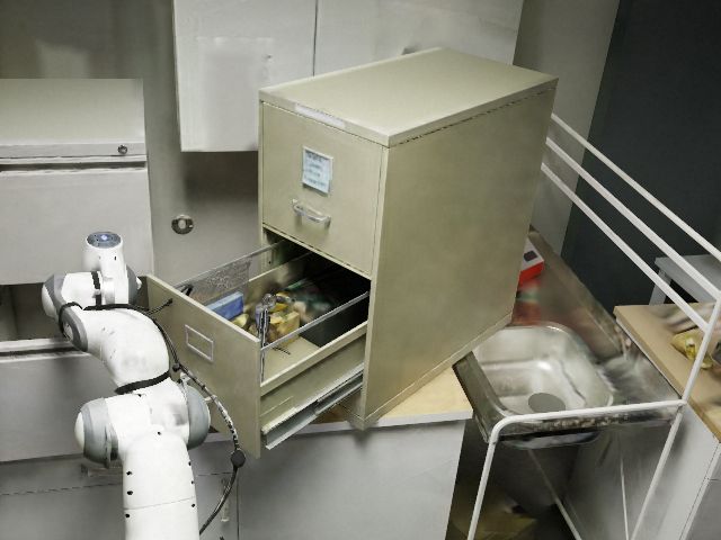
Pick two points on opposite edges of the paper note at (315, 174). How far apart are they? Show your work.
Physical span ≈ 7.2 cm
Edge pixels: (314, 187), (318, 156)
Span in pixels = √((318 − 314)² + (187 − 156)²) = 31 px
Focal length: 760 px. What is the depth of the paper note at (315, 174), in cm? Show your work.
Distance from the camera = focal length × physical span ÷ span in pixels = 760 × 7.2 ÷ 31 = 176.5 cm
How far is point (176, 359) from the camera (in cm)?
135.1
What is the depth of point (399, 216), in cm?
165.3
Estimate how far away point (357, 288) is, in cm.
198.7
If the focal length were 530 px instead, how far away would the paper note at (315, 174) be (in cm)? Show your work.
Distance from the camera = focal length × physical span ÷ span in pixels = 530 × 7.2 ÷ 31 = 123.1 cm
